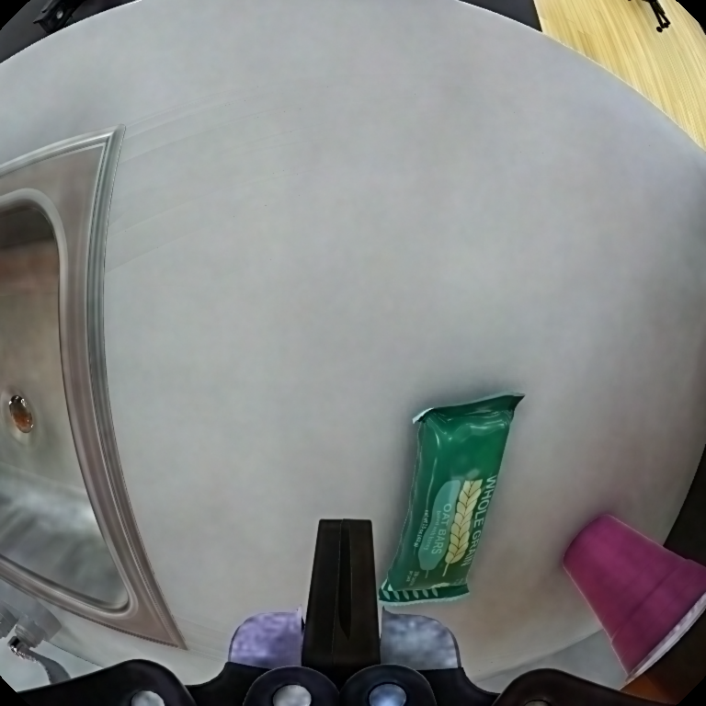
Operator: What's the distance to the spot at (x=381, y=406) from the camera position?
1) 22.6 cm 2) 34.9 cm 3) 53.7 cm 4) 14.7 cm
Robot: 4
Operator: What's the spatial distance between the green snack bar @ (x=452, y=475) and the magenta cup @ (x=648, y=573)?
1) 34.8 cm 2) 16.5 cm
Robot: 2
Operator: How far back from the lens is the green snack bar @ (x=452, y=475)?
1) 8.8 cm 2) 19.5 cm 3) 13.1 cm
Robot: 3
Operator: What's the z-distance of the magenta cup @ (x=648, y=573) from the camera?
1) 1.2 cm 2) 5.3 cm 3) 2.6 cm 4) 11.1 cm
Robot: 4
Operator: Find the distance between the spot at (x=67, y=467) and the spot at (x=603, y=265).
1) 49.0 cm 2) 30.9 cm 3) 19.5 cm
Robot: 1
